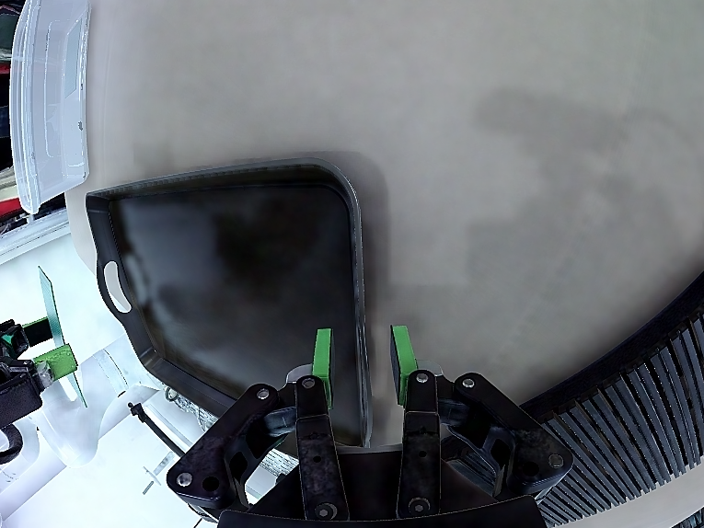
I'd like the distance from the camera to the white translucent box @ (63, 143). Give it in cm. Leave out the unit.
24.8
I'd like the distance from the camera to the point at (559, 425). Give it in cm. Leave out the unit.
13.6
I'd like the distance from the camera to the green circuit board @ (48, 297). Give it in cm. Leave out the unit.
16.9
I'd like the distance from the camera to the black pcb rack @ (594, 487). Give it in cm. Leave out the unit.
14.4
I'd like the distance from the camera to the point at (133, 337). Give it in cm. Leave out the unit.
37.1
